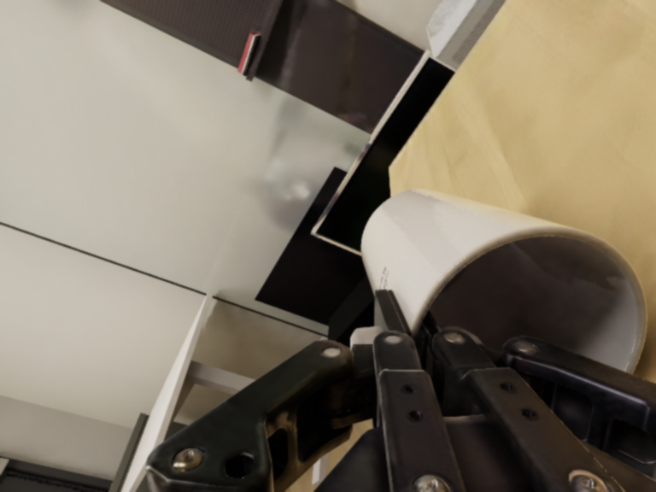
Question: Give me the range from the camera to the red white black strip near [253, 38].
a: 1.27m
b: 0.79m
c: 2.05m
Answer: a

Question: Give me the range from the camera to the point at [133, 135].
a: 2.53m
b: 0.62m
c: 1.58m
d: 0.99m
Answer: c

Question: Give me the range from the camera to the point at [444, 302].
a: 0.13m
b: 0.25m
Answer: b

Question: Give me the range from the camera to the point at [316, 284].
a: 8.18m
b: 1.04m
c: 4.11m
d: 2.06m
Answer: d

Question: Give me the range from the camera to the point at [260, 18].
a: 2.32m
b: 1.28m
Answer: b

